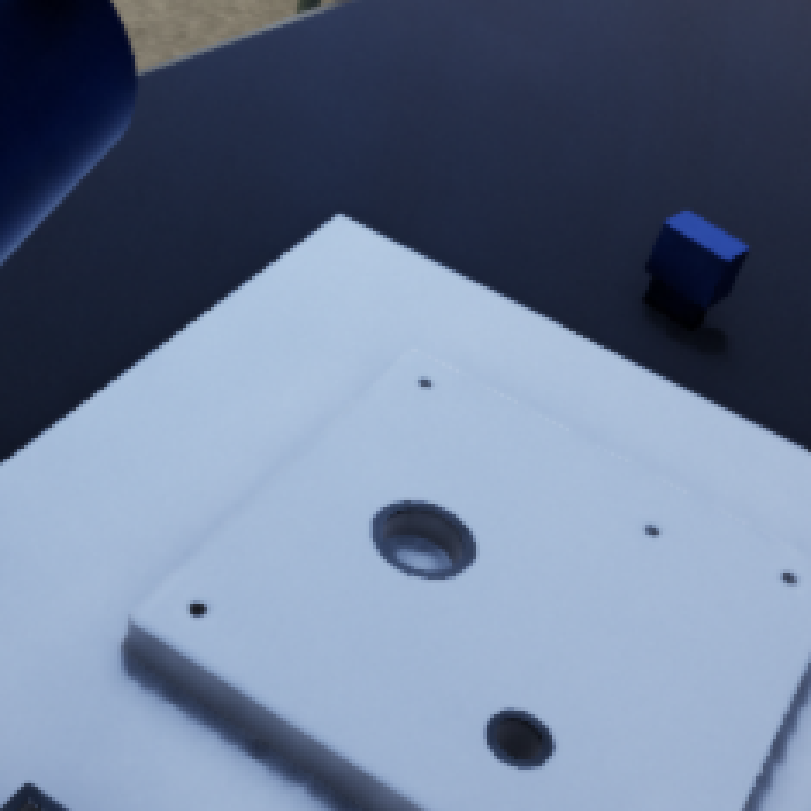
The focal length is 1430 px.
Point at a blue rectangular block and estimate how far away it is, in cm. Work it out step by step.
Pixel: (691, 250)
Endpoints: (662, 313), (714, 228)
Size in pixels = √((714 − 662)² + (313 − 228)²) = 100 px
Real size ≈ 2.8 cm
Depth = focal length × real size ÷ size in pixels = 1430 × 2.8 ÷ 100 = 40.0 cm
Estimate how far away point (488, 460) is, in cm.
31.2
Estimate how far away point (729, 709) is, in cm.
27.1
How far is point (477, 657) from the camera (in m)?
0.268
